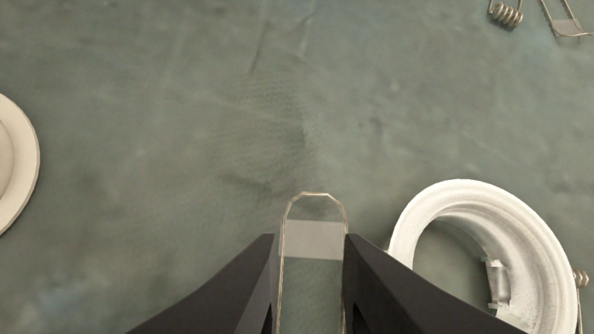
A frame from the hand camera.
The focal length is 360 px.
In the gripper frame, what's the up/down move from the current aim to the metal spring clip near (559, 30)? Tell me briefly. Around 0.041 m up, I think.
What direction, left or right, puts the gripper in line with the metal spring clip near (559, 30)? Tell me briefly. Right, no doubt.
is the white housing near (540, 302) on the gripper's right side
(yes/no) yes
Find the distance between the white housing near (540, 302) and the camera. Tell me briefly. Approximately 0.110 m.
Measured only along the gripper's pointing direction, how far away from the fingertips is the metal spring clip near (559, 30)? Tell me briefly. Still 0.126 m.
